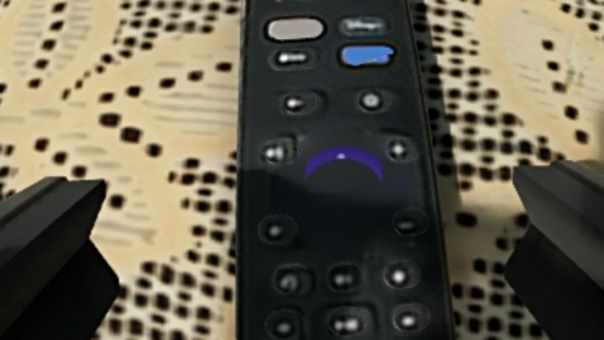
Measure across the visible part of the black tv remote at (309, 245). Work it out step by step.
Real size: about 5.0 cm
Endpoints: (235, 250), (445, 237)
Size in the image = sqrt((445 - 235)^2 + (250 - 237)^2) = 210 px
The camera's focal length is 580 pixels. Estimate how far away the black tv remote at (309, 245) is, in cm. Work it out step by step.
Distance = focal length * real size / size in the image = 580 * 5.0 / 210 = 13.8 cm
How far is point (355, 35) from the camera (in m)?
0.152
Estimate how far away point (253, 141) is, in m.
0.142
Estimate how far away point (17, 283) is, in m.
0.062
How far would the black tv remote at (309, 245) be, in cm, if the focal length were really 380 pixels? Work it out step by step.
Distance = focal length * real size / size in the image = 380 * 5.0 / 210 = 9.0 cm
